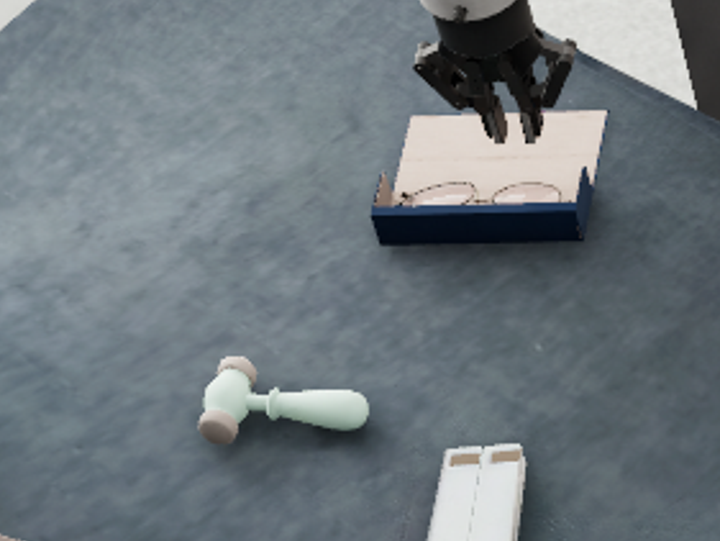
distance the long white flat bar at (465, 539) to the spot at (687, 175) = 0.41 m
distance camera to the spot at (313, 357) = 3.44 m
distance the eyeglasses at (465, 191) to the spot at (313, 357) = 0.19 m
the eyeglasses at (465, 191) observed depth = 3.49 m
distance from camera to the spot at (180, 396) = 3.44 m
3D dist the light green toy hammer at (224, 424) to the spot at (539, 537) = 0.28 m
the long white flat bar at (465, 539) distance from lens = 3.25 m
